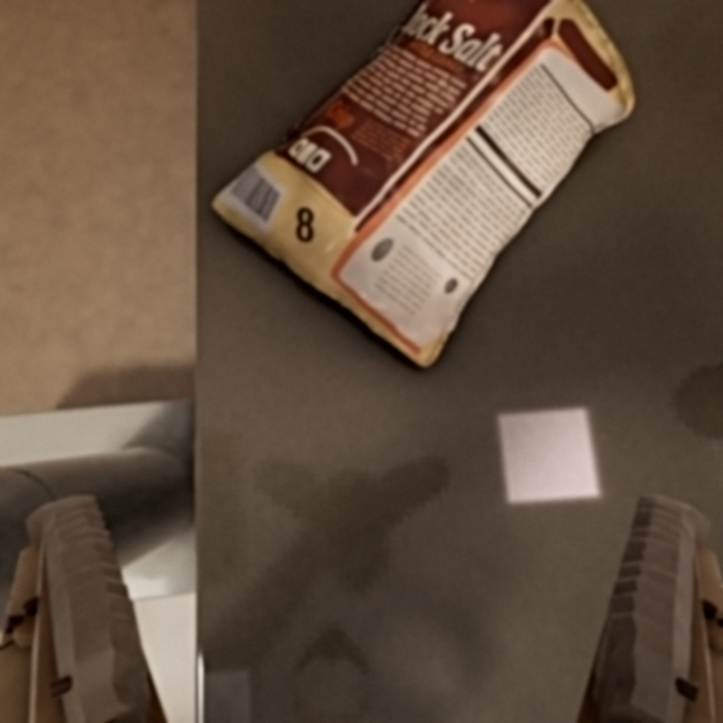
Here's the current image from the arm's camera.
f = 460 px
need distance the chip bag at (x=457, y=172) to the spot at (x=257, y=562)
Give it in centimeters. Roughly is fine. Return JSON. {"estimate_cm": 27}
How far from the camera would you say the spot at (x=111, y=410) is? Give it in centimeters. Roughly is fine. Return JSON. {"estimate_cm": 86}
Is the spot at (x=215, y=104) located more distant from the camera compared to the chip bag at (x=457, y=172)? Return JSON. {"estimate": true}
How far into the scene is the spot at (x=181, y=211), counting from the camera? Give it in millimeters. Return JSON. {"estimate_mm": 1210}
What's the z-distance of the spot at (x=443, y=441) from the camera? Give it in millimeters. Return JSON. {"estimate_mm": 296}
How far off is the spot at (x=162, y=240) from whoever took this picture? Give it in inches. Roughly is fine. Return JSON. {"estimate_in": 47}
